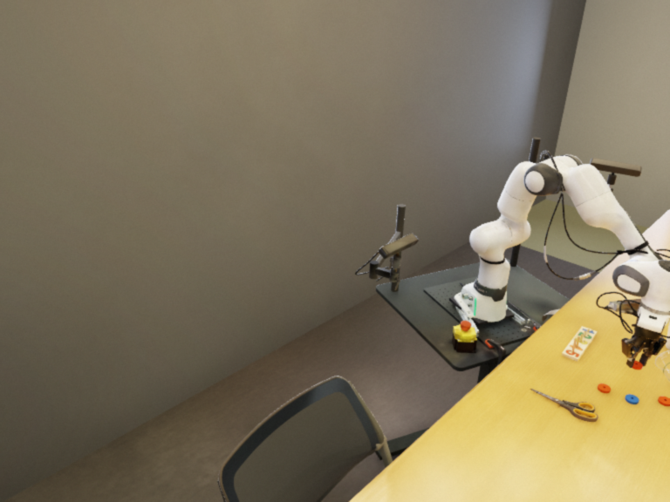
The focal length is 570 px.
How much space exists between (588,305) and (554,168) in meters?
0.712

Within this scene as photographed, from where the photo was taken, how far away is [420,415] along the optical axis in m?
3.074

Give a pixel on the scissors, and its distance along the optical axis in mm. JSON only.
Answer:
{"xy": [568, 405], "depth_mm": 1682}

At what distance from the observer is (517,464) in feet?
4.887

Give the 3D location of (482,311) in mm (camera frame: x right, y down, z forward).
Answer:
(565, 231, 2179)

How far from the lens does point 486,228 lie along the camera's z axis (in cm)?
202.0

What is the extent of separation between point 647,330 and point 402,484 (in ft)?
2.879

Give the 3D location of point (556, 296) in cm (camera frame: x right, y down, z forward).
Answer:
(94.7, 19.6, 244.5)

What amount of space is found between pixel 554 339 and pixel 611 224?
476 mm

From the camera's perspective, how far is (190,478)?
2.660 metres

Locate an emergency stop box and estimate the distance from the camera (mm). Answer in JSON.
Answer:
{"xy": [461, 334], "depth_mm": 2053}

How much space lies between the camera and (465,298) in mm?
2243

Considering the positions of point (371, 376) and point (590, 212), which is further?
point (371, 376)

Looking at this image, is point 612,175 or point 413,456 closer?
point 413,456

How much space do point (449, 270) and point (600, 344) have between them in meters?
0.794

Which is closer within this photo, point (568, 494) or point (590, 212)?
point (568, 494)

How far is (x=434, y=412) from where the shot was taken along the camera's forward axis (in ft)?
10.154

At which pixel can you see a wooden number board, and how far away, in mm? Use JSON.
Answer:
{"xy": [577, 347], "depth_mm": 1941}

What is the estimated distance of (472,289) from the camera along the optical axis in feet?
7.275

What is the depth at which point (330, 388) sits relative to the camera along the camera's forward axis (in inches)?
56.41
